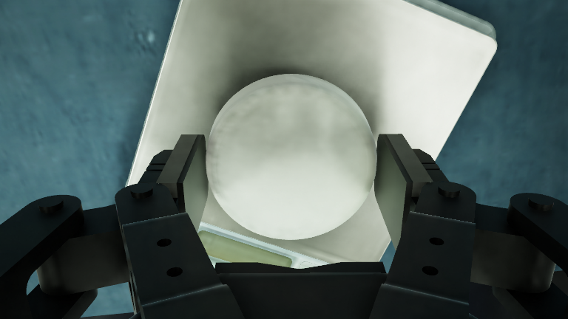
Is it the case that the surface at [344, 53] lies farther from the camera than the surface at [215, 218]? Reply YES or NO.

NO

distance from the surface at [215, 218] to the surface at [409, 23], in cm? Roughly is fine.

Approx. 10cm

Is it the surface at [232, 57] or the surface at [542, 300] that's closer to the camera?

The surface at [542, 300]

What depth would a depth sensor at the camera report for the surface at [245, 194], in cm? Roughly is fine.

Approx. 16cm

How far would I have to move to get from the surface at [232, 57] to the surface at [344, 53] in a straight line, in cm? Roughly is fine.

Approx. 4cm

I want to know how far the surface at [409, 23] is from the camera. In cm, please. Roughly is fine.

Approx. 16cm

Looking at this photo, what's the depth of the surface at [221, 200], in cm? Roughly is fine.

Approx. 16cm

